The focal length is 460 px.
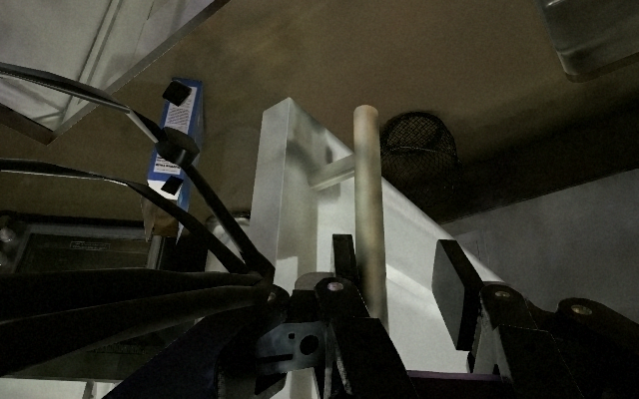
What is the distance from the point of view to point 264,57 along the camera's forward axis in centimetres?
76.4

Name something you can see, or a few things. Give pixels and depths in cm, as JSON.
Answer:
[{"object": "black round basket", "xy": [412, 116], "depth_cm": 87.7}]

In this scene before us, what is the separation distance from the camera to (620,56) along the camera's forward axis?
2.541 ft

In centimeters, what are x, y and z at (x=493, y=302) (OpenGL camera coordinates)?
(4.6, -2.7, -12.0)

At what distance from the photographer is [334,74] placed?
791 millimetres

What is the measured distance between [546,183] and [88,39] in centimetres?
115.0

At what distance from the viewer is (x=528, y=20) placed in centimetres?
68.6

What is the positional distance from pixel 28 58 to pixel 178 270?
0.719 metres

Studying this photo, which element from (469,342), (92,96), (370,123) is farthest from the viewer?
(370,123)

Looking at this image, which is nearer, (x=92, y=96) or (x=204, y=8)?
(x=92, y=96)

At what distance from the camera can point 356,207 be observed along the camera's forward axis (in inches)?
7.05

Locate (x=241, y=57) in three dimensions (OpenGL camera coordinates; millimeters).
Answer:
(-132, 239, -765)

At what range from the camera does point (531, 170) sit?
3.036 ft

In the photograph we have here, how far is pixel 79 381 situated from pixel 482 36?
1048 mm

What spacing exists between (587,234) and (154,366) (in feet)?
2.955

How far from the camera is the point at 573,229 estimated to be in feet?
2.772

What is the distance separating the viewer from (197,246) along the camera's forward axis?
1432 millimetres

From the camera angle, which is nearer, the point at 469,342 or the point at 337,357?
the point at 337,357
